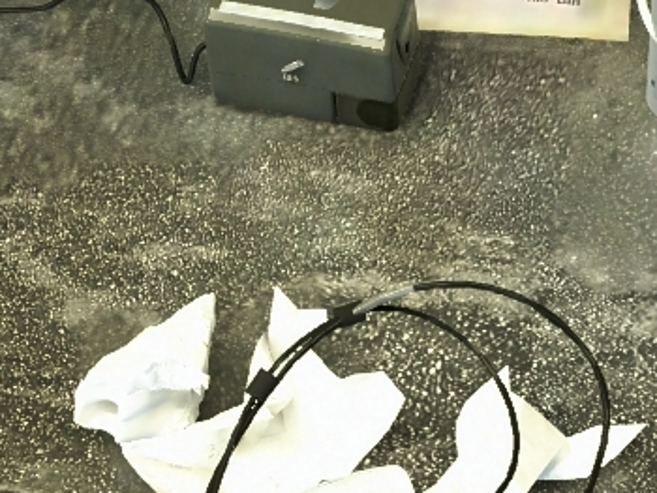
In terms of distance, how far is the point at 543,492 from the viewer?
1033 mm

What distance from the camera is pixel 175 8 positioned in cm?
132.7

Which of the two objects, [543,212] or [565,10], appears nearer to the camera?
[543,212]

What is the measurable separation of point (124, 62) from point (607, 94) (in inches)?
15.85

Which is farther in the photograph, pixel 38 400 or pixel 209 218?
pixel 209 218

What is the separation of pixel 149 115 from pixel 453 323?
1.053 feet

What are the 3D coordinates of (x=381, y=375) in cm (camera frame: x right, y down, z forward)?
(3.6, 8.6, 102.5)

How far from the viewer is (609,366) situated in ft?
3.56

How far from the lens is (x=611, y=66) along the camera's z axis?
1.25 m

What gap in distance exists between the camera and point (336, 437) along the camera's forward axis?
3.346 ft

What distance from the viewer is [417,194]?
46.78 inches

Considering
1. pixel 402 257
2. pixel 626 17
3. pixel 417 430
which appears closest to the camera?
pixel 417 430

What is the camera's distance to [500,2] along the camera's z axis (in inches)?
51.15

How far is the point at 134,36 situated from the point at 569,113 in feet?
1.24

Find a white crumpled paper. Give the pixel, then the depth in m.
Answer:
[160, 388], 1.040 m

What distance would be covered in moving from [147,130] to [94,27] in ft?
0.43

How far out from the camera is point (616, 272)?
113.2cm

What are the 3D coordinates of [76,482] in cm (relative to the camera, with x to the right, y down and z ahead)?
(-17.4, 16.3, 106.2)
